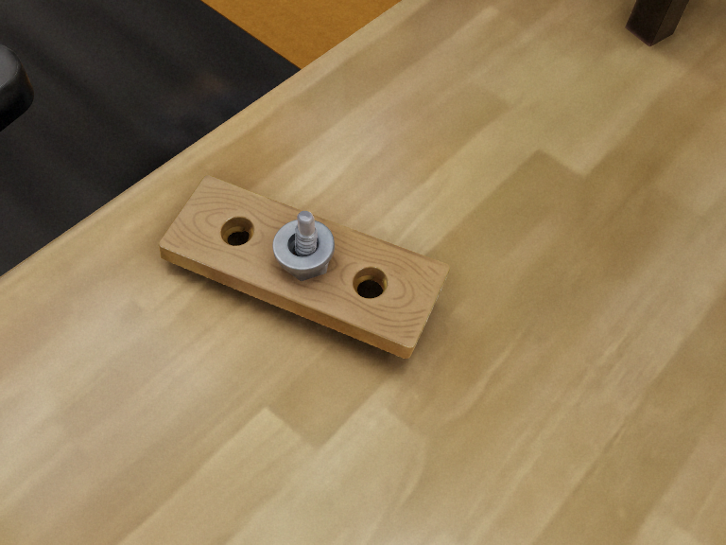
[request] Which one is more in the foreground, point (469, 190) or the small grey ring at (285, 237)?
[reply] small grey ring at (285, 237)
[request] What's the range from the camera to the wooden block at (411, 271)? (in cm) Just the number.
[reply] 31.9
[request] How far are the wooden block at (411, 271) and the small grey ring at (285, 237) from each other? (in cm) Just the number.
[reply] 5.2
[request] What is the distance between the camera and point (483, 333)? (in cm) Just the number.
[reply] 33.5
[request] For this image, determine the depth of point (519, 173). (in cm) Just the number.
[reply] 38.4
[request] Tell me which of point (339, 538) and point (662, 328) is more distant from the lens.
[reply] point (662, 328)
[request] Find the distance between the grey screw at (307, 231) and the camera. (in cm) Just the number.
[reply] 29.8
